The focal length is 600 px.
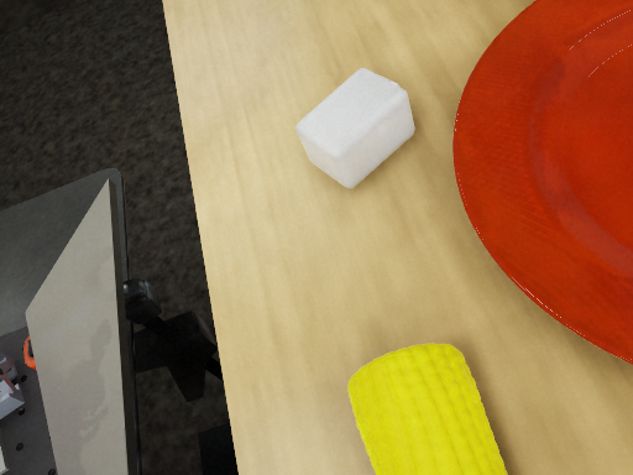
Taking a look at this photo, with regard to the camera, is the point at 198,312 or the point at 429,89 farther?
the point at 198,312

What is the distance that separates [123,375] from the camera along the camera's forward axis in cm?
35.9

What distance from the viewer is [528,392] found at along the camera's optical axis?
0.25 metres

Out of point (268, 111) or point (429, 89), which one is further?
point (268, 111)

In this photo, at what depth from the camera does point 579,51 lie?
319mm

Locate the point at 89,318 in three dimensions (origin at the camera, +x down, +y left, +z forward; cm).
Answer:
(5.2, 14.6, 38.6)

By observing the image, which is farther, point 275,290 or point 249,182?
point 249,182

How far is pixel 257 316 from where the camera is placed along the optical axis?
0.31 meters

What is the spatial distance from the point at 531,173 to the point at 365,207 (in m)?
0.09

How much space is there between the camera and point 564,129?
0.30m

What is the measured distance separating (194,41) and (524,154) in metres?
0.27

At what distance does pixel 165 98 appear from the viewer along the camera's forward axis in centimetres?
170.3

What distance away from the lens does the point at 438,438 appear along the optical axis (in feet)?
0.68

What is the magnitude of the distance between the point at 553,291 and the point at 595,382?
40 mm

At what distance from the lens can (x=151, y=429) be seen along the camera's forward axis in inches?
46.46

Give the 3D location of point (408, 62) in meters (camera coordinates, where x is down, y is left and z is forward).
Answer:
(-0.108, -0.057, 0.370)

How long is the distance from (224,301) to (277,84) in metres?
0.16
